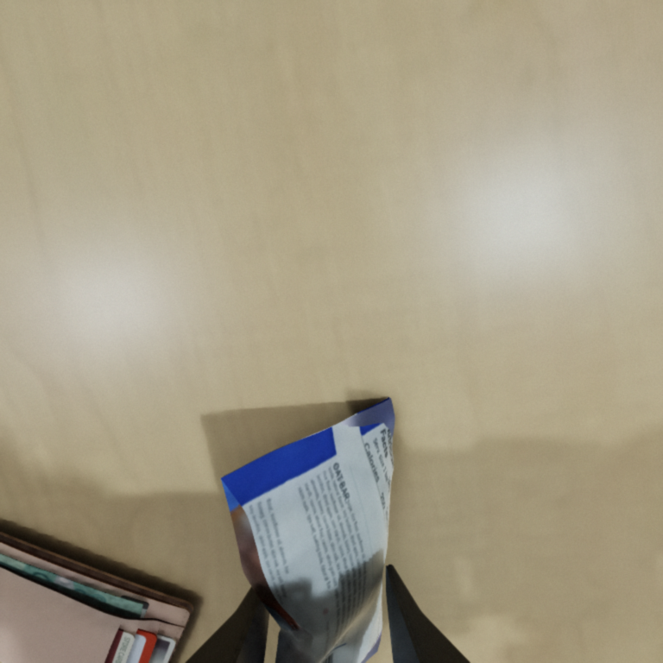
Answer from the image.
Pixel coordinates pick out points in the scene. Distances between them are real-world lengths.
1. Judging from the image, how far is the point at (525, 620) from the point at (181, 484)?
17.8 centimetres or so.
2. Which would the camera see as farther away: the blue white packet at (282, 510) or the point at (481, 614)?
It would be the point at (481, 614).
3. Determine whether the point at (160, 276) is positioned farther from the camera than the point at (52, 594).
No.
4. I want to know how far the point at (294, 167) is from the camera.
Around 12.7 centimetres.
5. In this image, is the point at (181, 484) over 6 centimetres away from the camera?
Yes.
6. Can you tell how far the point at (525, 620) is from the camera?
About 17.3 centimetres.
